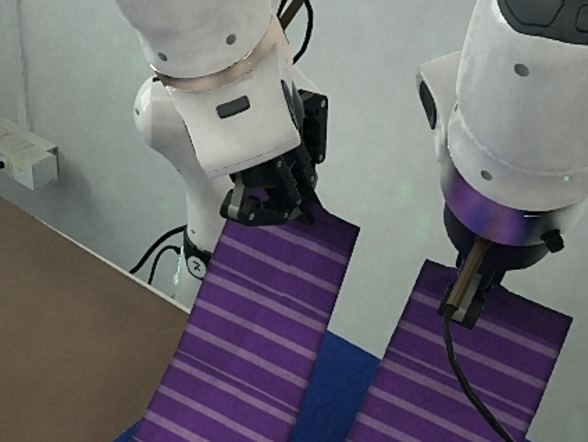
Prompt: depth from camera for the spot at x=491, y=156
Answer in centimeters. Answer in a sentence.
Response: In this image, the depth of the spot at x=491, y=156 is roughly 37.0 centimetres.

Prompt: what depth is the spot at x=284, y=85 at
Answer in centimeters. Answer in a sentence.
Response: The spot at x=284, y=85 lies at roughly 48.4 centimetres from the camera.

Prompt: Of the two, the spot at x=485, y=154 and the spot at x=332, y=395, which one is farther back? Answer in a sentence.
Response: Of the two, the spot at x=485, y=154 and the spot at x=332, y=395, the farther is the spot at x=332, y=395.

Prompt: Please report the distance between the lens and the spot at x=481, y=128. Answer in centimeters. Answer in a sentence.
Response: Seen from the camera, the spot at x=481, y=128 lies at a depth of 35.6 centimetres.

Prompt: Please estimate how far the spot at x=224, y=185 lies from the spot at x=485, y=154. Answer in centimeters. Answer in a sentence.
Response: The estimated distance from the spot at x=485, y=154 to the spot at x=224, y=185 is 70.1 centimetres.

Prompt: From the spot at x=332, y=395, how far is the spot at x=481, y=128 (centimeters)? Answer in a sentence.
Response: The distance of the spot at x=332, y=395 from the spot at x=481, y=128 is about 51.2 centimetres.

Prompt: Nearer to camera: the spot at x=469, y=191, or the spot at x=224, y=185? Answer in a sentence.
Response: Of the spot at x=469, y=191 and the spot at x=224, y=185, the shallower in depth is the spot at x=469, y=191.

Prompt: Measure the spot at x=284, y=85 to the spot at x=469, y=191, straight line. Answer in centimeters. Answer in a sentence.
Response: In the real scene, the spot at x=284, y=85 and the spot at x=469, y=191 are separated by 14.3 centimetres, point to point.

